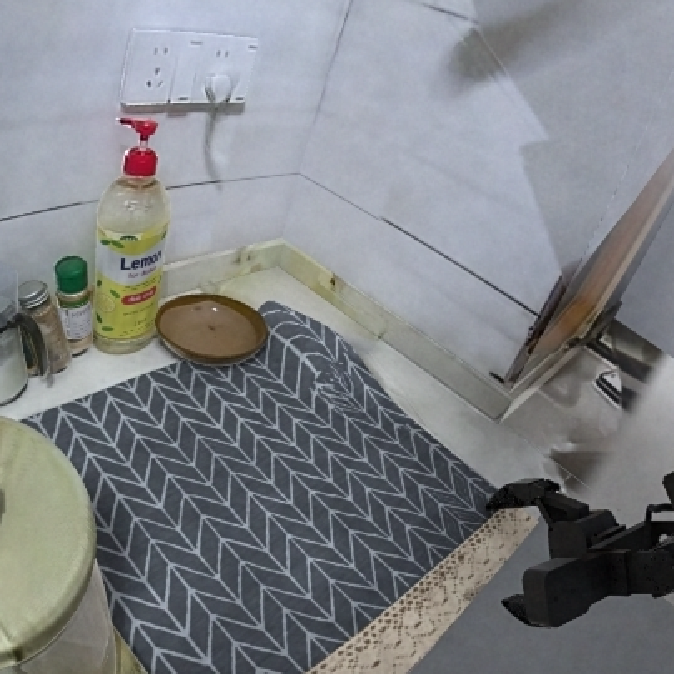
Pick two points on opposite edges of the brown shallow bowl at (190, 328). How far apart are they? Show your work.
True size ≈ 13.7 cm
Edge pixels: (156, 329), (267, 329)
Apparent size = 267 − 156 = 111 px
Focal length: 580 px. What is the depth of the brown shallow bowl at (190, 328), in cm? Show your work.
Distance from the camera = focal length × true size / apparent size = 580 × 13.7 / 111 = 71.6 cm
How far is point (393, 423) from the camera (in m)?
0.692
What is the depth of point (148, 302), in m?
0.624
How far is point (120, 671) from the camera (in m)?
0.342
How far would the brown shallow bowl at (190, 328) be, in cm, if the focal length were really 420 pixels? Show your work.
Distance from the camera = focal length × true size / apparent size = 420 × 13.7 / 111 = 51.8 cm
